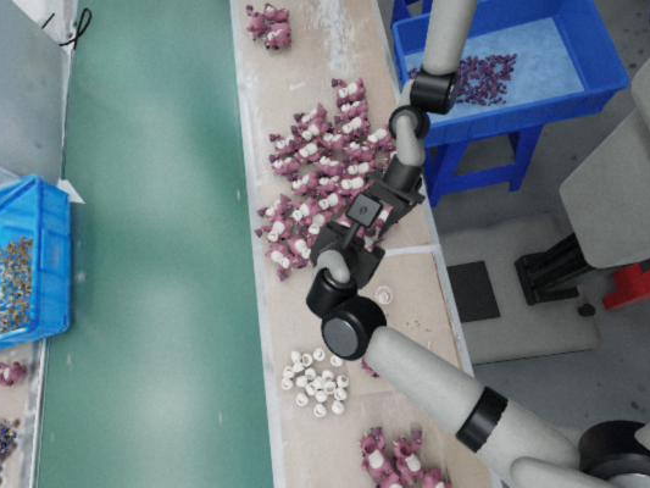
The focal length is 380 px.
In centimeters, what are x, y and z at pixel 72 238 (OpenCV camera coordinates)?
(-72.4, -1.5, 103.3)

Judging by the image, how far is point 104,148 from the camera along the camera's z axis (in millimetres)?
1108

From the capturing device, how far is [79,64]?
123.1 centimetres

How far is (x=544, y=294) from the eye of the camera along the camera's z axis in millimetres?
1227

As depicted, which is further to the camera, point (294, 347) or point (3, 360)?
point (3, 360)

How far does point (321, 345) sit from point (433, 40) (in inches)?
24.16

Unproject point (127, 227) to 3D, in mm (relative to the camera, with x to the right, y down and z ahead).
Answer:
(-551, -46, 1012)

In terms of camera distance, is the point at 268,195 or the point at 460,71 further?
the point at 460,71

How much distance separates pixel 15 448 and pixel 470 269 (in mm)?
1422

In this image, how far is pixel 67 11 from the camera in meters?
1.313

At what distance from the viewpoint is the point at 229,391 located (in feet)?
2.764

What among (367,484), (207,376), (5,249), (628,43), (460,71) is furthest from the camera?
(628,43)

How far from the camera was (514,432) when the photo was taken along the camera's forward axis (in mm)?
358

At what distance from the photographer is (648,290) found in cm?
124.8

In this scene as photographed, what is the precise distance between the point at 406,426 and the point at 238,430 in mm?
360

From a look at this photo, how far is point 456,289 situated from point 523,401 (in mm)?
486

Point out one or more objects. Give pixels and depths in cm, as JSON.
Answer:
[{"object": "blue plastic bin", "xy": [7, 256], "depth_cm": 102.6}, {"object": "faceless toy dragon", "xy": [405, 455], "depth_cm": 73.5}]

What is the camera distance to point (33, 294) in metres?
0.855
